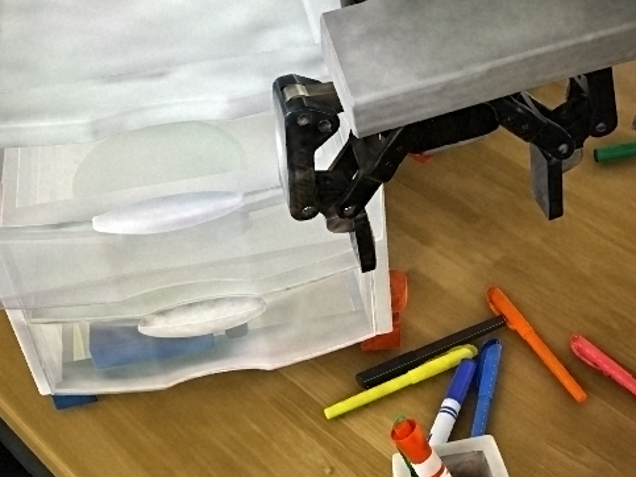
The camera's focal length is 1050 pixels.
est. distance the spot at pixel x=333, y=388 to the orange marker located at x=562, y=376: 18.2 cm
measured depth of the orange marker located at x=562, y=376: 82.7 cm
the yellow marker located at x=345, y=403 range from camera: 82.5 cm
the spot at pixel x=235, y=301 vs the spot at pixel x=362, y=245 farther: The spot at pixel x=235, y=301
